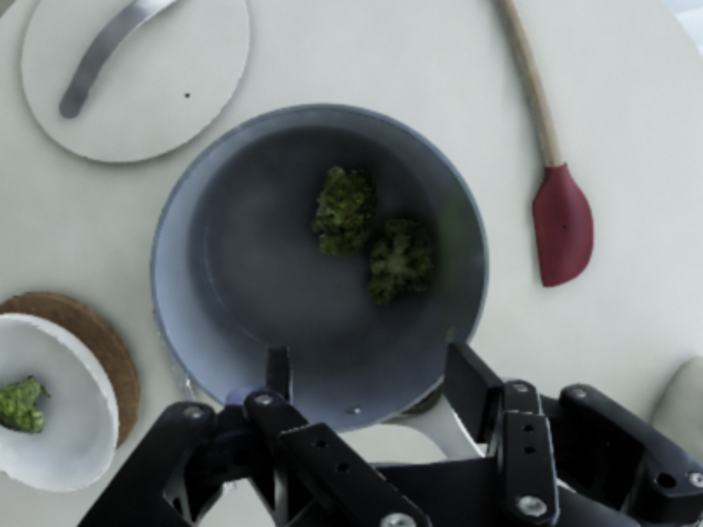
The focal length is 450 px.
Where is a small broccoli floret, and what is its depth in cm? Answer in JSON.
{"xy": [13, 400], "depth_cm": 34.1}
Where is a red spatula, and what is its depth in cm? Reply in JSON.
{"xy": [557, 200], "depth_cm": 34.5}
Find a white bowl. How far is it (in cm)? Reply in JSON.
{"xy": [47, 458], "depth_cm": 39.2}
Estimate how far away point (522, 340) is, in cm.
39.4
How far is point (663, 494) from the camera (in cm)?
6.6
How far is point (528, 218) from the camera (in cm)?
36.1
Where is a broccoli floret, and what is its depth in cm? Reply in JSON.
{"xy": [355, 195], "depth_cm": 30.0}
